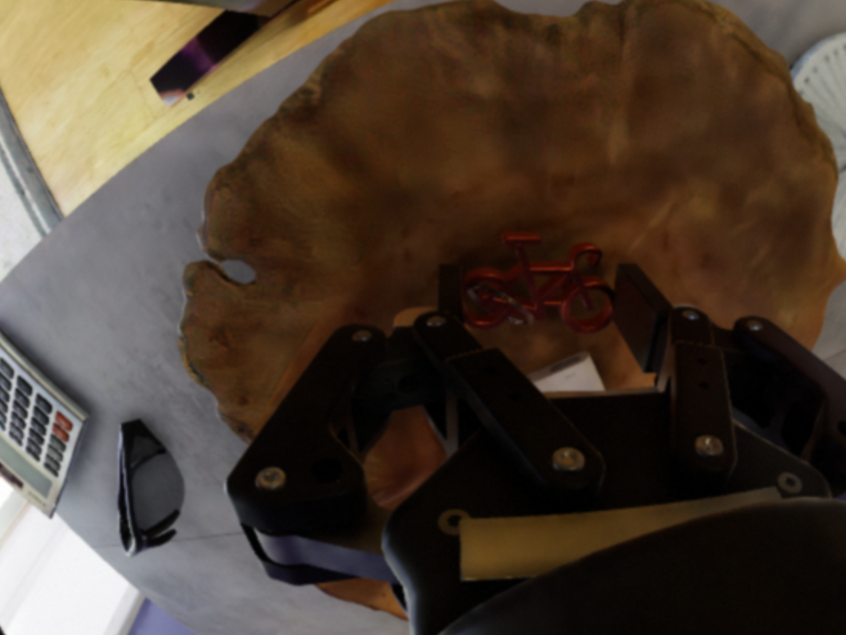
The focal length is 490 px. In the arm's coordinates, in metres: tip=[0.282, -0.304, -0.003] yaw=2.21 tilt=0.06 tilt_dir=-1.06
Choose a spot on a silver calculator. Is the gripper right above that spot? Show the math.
Silver calculator: at (3, 398)
Going straight down, the gripper lands at: (533, 270)
Offset right in the picture ≈ -0.331 m
Offset up in the picture ≈ -0.084 m
Picture right, in the arm's axes = (cos(yaw), sin(yaw)) = (cos(2.21), sin(2.21)) = (-0.597, 0.803)
Picture up, in the arm's axes = (-sin(yaw), cos(yaw)) = (-0.803, -0.597)
Move = offset right × picture right + offset up × picture up = -0.331 × (-0.597, 0.803) + (-0.084) × (-0.803, -0.597) = (0.265, -0.216) m
New position = tip + move = (0.282, -0.304) + (0.265, -0.216) = (0.547, -0.520) m
Length of the move = √(0.265² + (-0.216)²) = 0.342 m
Lined up (within 0.02 m)? 0.342 ≥ 0.02, so no
